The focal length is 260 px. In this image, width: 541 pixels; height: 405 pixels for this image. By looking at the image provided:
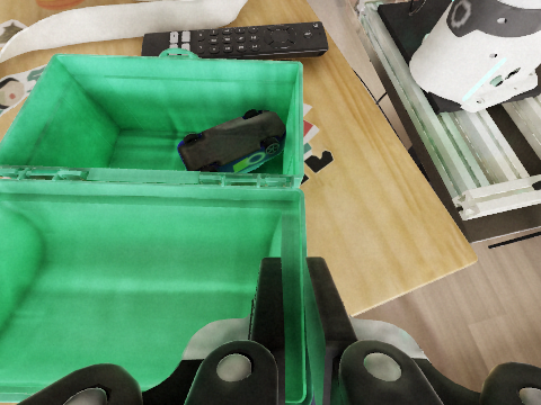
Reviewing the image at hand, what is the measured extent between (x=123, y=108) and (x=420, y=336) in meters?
1.226

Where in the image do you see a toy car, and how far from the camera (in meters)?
(248, 132), 0.160 meters

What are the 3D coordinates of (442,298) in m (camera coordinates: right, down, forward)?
(0.722, 0.404, 1.044)

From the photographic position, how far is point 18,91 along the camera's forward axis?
21.5cm

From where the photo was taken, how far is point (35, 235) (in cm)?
12.6

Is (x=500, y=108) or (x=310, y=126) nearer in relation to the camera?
(x=310, y=126)

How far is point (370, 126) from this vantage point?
20.2 centimetres

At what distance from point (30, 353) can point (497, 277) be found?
148.2 cm

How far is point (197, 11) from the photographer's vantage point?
22.8cm

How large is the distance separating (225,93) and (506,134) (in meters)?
0.555

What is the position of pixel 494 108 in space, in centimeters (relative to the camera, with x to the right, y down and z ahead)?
(43.5, -18.2, 48.0)

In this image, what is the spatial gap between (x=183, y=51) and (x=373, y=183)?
147 millimetres

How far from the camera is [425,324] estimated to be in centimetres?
100.7

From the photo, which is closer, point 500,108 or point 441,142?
point 441,142

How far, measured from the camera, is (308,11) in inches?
10.10

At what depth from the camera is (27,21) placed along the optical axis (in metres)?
0.248

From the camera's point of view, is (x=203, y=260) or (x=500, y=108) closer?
(x=203, y=260)

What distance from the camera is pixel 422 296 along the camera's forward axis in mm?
1047
